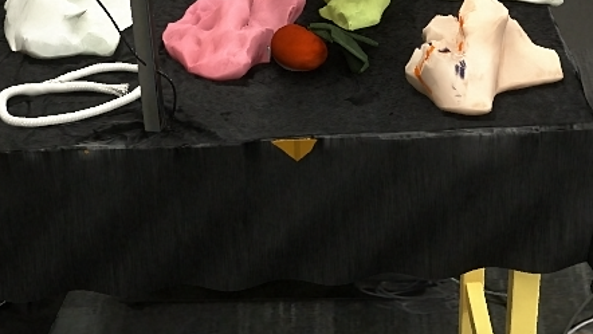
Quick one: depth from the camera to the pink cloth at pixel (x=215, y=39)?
206 cm
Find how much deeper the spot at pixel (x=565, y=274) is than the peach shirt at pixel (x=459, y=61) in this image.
114 cm
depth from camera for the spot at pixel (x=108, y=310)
306 cm
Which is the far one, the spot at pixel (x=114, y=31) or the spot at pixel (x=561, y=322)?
the spot at pixel (x=561, y=322)
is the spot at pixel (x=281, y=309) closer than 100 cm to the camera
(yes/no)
no
